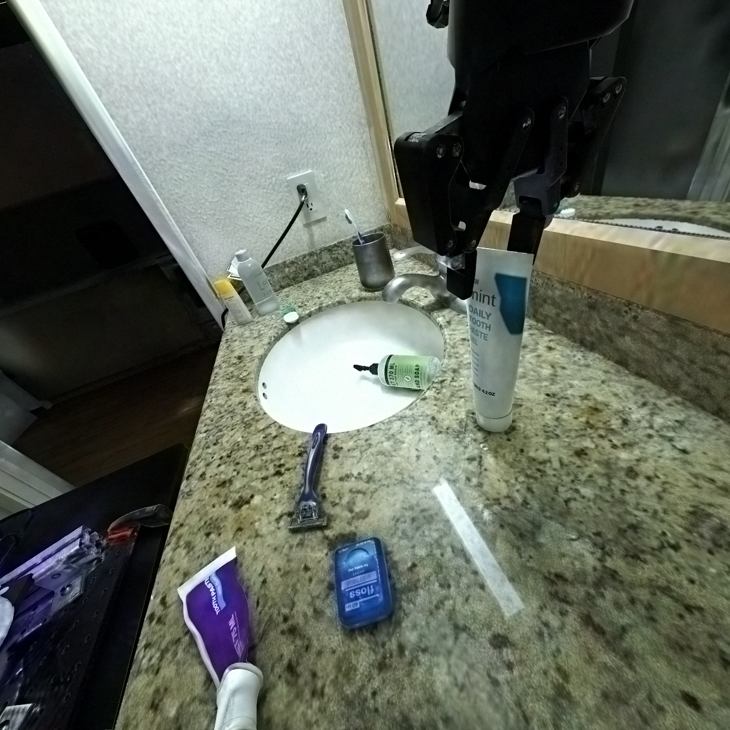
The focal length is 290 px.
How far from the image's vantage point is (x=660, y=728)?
5.89 inches

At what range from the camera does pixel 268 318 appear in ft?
2.390

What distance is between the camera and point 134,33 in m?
0.562

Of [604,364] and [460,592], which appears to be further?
[604,364]

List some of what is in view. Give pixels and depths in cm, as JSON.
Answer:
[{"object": "grey metal cup", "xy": [368, 257], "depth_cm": 63.2}, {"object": "blue floss container", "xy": [357, 605], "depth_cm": 21.1}, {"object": "translucent bottle", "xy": [254, 271], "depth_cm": 68.4}]

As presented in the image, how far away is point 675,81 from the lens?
209 mm

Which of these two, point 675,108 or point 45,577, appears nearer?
point 675,108

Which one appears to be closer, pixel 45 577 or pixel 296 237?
pixel 45 577

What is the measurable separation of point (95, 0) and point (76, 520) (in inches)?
37.83

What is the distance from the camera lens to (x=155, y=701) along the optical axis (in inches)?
8.49

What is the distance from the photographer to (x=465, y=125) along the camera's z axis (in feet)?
0.435

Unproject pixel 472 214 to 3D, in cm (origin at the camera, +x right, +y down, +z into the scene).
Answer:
(6.2, -8.7, 16.2)

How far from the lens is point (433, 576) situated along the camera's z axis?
0.226 meters

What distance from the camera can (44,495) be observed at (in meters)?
1.097

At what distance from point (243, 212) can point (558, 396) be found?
83.3cm

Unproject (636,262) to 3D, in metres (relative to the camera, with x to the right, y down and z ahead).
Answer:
(0.262, -0.100, 0.269)

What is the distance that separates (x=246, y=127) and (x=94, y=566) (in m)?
0.907

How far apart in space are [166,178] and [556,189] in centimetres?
85.7
